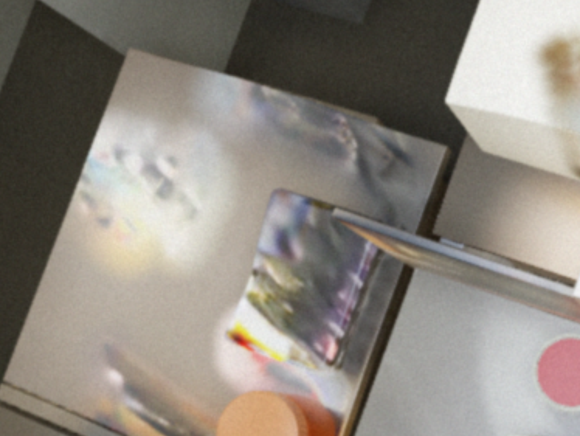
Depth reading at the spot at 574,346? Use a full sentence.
The distance from the camera to the spot at 574,346 is 1.43 m.
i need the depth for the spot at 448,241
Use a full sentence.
From where the picture was taken, the spot at 448,241 is about 1.59 m away.
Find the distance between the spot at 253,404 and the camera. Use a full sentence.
Looking through the camera, the spot at 253,404 is about 1.88 m away.
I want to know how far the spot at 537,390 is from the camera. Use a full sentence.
From where the picture was taken, the spot at 537,390 is about 1.44 m away.
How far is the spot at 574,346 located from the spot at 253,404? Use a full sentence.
The vector from the spot at 574,346 to the spot at 253,404 has a length of 0.63 m.
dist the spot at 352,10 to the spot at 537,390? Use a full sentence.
In the real scene, the spot at 352,10 and the spot at 537,390 are separated by 1.78 m, point to point.
